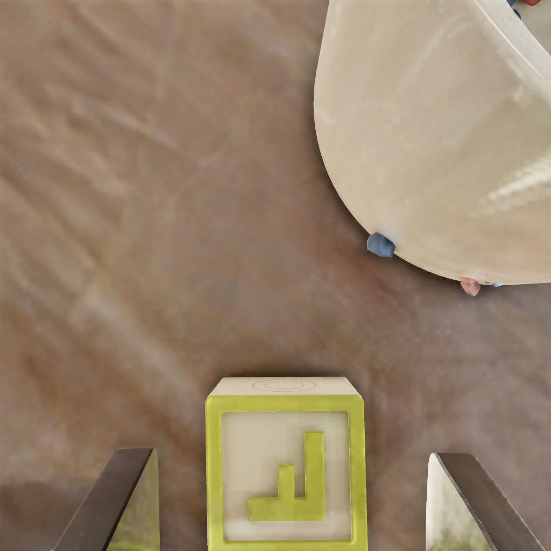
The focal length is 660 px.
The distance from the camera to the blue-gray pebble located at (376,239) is 0.133m.
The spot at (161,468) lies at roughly 0.149m from the camera.
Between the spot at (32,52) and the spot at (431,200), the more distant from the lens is the spot at (32,52).
